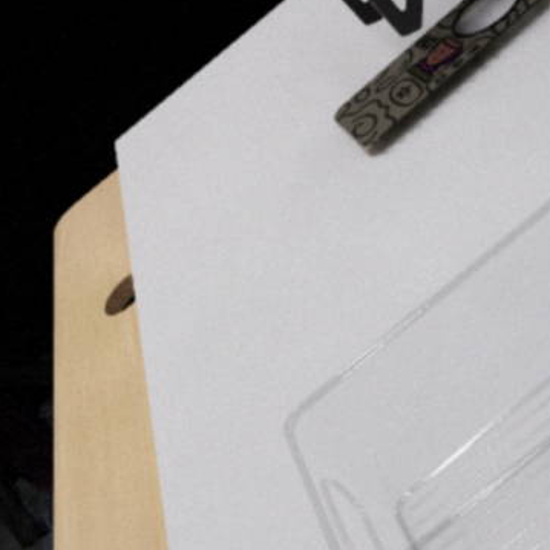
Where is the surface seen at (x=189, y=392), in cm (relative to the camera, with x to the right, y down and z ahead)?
(-5.3, 7.4, 57.0)

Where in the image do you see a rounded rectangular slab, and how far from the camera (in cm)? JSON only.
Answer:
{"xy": [385, 95], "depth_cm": 63.8}

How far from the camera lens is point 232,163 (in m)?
0.758

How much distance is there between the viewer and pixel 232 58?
3.028ft

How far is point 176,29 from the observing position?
1729mm

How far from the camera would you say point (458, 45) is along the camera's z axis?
24.33 inches

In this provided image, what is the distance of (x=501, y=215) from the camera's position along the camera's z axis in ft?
1.587

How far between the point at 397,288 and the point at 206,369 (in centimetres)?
14.3

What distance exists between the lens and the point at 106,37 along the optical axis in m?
1.701

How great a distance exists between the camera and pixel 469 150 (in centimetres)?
54.5

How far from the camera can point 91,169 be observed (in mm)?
1784

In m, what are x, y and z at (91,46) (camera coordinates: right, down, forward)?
(-0.323, -0.406, 1.699)
